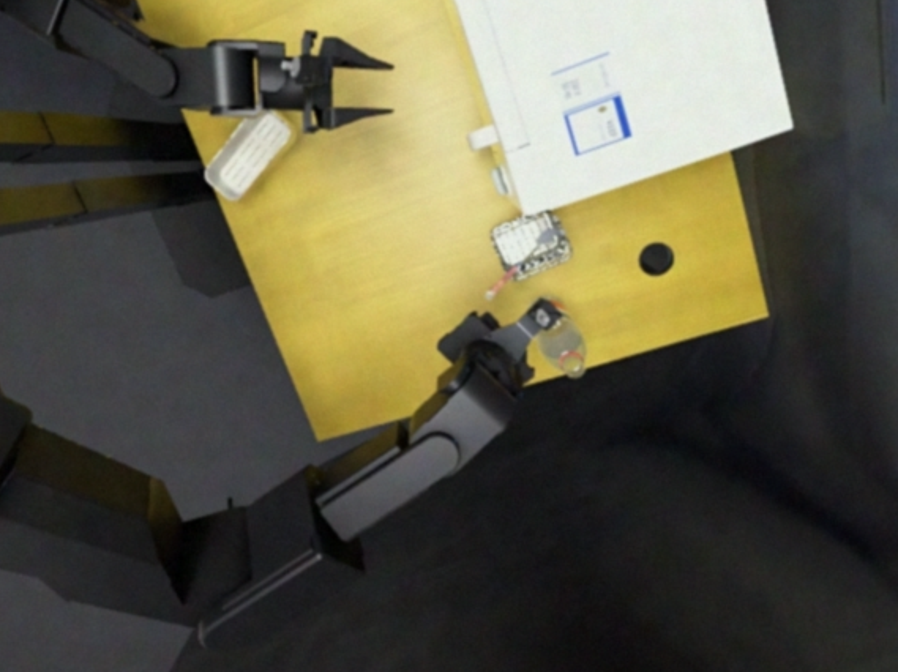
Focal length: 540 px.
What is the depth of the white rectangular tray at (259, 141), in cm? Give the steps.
True size ≈ 16.2 cm
Edges: (217, 190), (283, 115)
Size in pixels = √((283 - 217)² + (190 - 115)²) = 100 px
Depth = focal length × true size / size in pixels = 540 × 16.2 / 100 = 87.5 cm
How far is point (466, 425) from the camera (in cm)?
52.2
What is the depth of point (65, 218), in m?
0.716
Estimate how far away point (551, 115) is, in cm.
59.8
